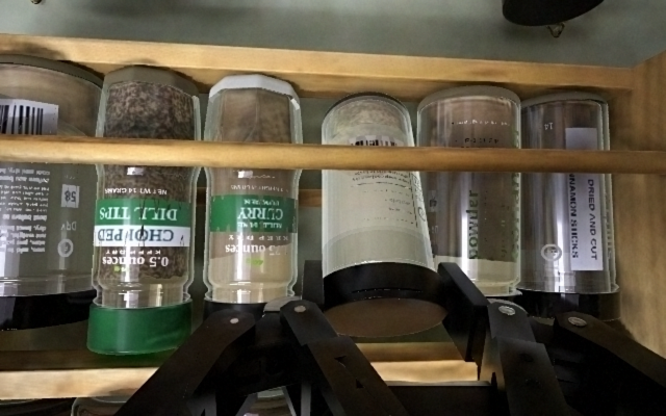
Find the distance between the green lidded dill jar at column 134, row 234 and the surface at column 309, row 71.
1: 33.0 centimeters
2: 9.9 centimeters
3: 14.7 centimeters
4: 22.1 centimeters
2
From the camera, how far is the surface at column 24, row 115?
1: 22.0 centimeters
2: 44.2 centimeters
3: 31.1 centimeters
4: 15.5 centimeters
4
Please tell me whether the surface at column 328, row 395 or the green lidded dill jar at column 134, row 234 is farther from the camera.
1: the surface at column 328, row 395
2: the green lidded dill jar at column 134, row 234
2
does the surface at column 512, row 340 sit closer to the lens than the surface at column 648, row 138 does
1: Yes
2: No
1
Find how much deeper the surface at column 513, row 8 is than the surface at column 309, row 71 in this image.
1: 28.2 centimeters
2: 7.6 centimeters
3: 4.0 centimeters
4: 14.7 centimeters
3
